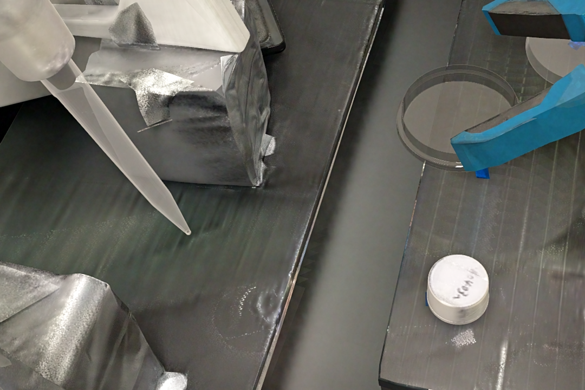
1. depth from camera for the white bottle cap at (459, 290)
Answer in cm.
52.8 centimeters.
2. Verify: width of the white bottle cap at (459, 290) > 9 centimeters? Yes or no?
No.
